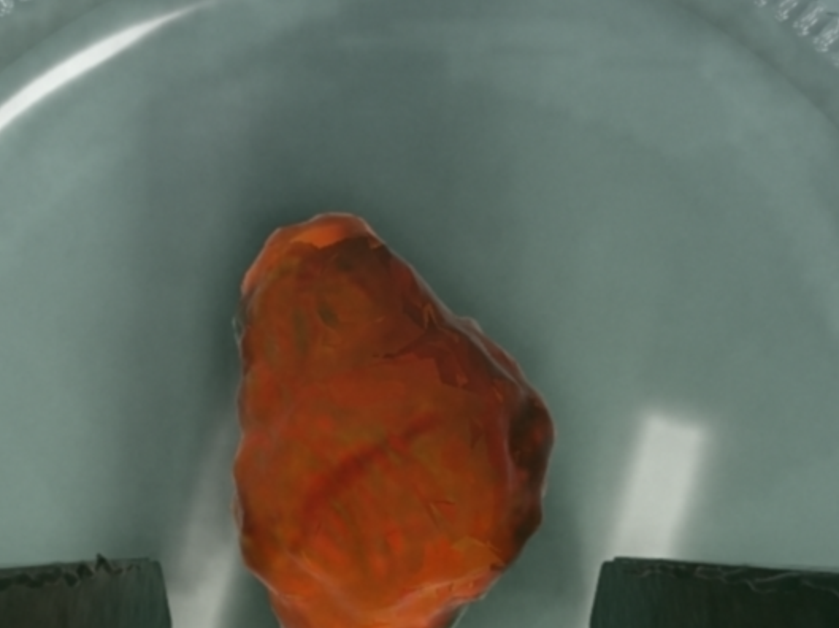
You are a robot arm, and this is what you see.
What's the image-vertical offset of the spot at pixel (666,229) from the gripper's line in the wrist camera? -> up 1.2in
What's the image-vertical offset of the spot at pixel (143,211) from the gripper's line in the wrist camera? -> up 1.3in
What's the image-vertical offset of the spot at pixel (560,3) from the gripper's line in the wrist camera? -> up 2.3in
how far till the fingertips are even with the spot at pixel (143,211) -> ~1.1in
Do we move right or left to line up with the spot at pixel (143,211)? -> left
